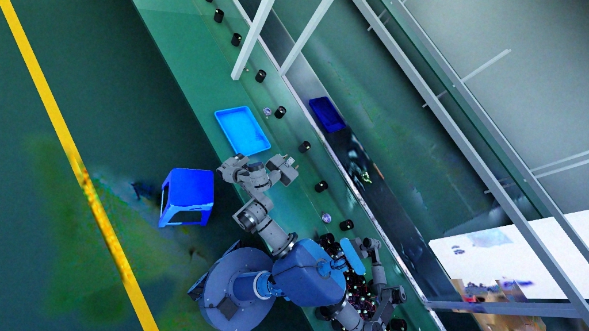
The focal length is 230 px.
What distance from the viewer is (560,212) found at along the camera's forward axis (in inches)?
46.73

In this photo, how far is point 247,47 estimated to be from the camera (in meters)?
1.670

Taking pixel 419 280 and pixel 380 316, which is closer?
pixel 380 316

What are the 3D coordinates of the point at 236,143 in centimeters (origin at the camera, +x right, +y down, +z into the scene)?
(-41.1, -15.8, 166.8)

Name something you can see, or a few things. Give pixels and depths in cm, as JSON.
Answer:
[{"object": "conveyor side rail", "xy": [410, 277], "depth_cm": 196.8}, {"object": "blue plastic stool", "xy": [194, 190], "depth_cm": 166.0}]

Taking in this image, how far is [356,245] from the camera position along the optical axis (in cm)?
160.7

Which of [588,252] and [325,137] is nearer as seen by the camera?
[588,252]

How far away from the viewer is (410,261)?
2069 millimetres

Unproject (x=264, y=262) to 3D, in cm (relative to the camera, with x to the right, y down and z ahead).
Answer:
(-24.0, 77.0, 186.2)

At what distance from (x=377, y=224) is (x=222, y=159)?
55.32 inches

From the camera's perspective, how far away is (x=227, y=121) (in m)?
1.709

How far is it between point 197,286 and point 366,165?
1788 millimetres

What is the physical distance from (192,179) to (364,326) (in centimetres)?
137.6

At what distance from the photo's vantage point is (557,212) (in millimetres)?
1185

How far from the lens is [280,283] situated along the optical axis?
110.9cm

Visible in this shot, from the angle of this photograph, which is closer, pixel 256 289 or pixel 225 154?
pixel 256 289

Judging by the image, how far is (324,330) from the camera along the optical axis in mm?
1418

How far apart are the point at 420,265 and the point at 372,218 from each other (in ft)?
2.069
